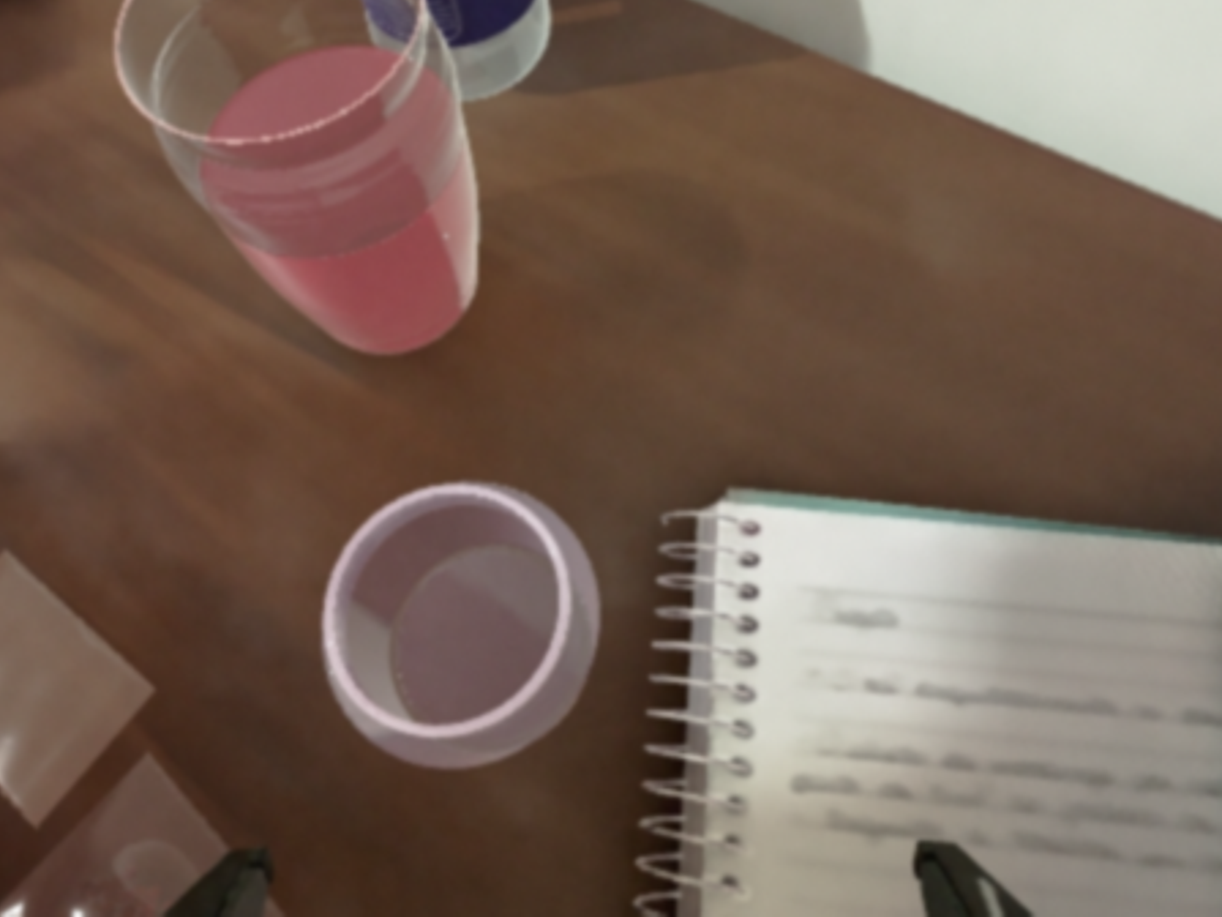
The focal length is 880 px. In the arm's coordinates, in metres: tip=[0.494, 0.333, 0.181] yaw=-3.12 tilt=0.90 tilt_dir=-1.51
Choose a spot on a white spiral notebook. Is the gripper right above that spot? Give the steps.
White spiral notebook: at (972, 727)
Spot straight below the gripper: (622, 823)
Offset right in the image ≈ 0.083 m
Offset up in the image ≈ 0.021 m
Image right, in the arm's axes = (cos(yaw), sin(yaw)) = (cos(-3.12), sin(-3.12)) = (-1.000, -0.022)
Image up, in the arm's axes = (-sin(yaw), cos(yaw)) = (0.022, -1.000)
Move = offset right * image right + offset up * image up = 0.083 * (-1.000, -0.022) + 0.021 * (0.022, -1.000) = (-0.083, -0.023) m
Goal = tip + move = (0.494, 0.333) + (-0.083, -0.023) = (0.411, 0.310) m
Length of the move = sqrt((-0.083)^2 + (-0.023)^2) = 0.086 m
Lined up (within 0.02 m)? 0.086 >= 0.02, so no
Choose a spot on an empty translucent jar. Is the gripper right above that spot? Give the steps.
Empty translucent jar: at (410, 615)
Spot straight below the gripper: (622, 823)
Offset right in the image ≈ -0.058 m
Offset up in the image ≈ 0.051 m
Image right, in the arm's axes = (cos(yaw), sin(yaw)) = (cos(-3.12), sin(-3.12)) = (-1.000, -0.022)
Image up, in the arm's axes = (-sin(yaw), cos(yaw)) = (0.022, -1.000)
Move = offset right * image right + offset up * image up = -0.058 * (-1.000, -0.022) + 0.051 * (0.022, -1.000) = (0.059, -0.050) m
Goal = tip + move = (0.494, 0.333) + (0.059, -0.050) = (0.553, 0.283) m
Length of the move = sqrt(0.059^2 + (-0.050)^2) = 0.077 m
Lined up (within 0.02 m)? 0.077 >= 0.02, so no
